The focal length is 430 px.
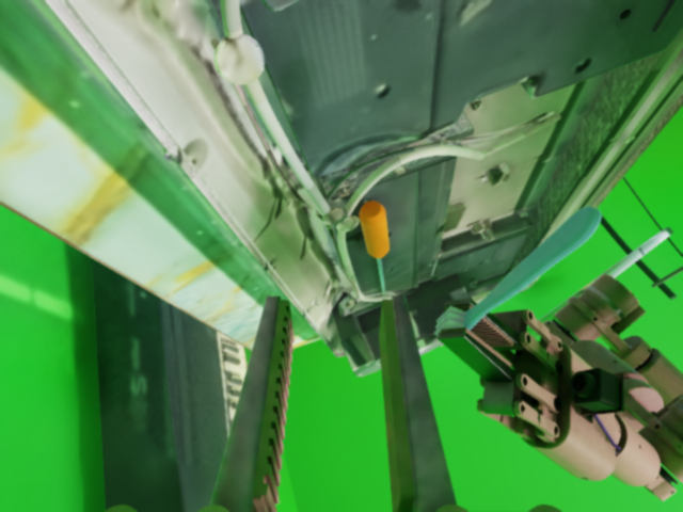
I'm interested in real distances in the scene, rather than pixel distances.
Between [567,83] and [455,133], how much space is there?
0.079m

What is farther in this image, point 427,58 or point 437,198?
point 437,198

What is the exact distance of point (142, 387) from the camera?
0.666 metres

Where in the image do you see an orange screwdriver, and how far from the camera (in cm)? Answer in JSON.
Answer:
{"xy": [377, 219], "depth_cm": 35.5}

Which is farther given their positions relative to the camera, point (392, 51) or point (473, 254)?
point (473, 254)

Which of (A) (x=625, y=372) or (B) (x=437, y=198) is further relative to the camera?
(A) (x=625, y=372)

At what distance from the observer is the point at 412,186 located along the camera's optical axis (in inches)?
14.38

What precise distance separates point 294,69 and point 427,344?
457 millimetres

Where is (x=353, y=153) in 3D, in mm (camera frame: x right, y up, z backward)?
(8, 67, -279)

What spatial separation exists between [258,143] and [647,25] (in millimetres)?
252

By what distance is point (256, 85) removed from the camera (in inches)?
7.36

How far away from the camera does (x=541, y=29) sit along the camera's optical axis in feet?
0.765

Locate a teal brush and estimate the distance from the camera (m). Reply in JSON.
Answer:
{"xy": [565, 245], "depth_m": 0.173}

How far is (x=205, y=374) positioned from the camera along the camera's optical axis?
2.545ft

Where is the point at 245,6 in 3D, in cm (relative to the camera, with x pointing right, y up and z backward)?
(-3.8, 9.9, -16.9)

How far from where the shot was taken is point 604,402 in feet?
0.945

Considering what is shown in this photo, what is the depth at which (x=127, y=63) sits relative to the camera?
182 mm

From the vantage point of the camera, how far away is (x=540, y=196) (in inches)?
21.34

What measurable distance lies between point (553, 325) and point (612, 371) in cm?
14.9
